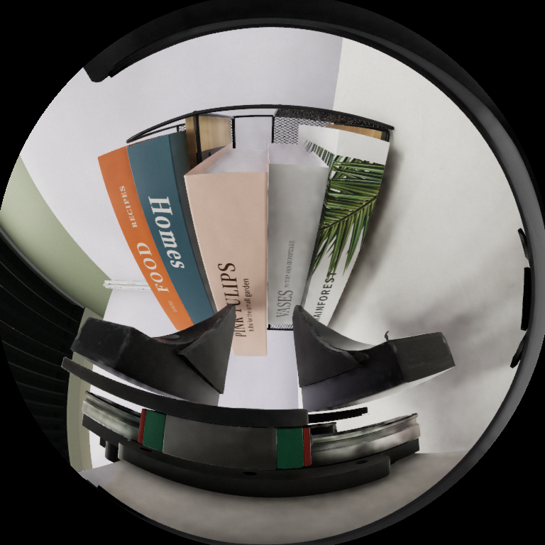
Which of these is closer to the viewer: the point at <139, 295> or the orange book at <118, 164>?
Answer:
orange book at <118, 164>
The black wire shelf at <201, 145>: more than 90 mm from the lens or not? Yes or no?
Answer:
Yes
So how far is the orange book at <118, 164> from the black wire shelf at <201, 145>? [millimeters]
Answer:
76
Depth to the point at <395, 279>, please. [millimeters]
Answer:
133
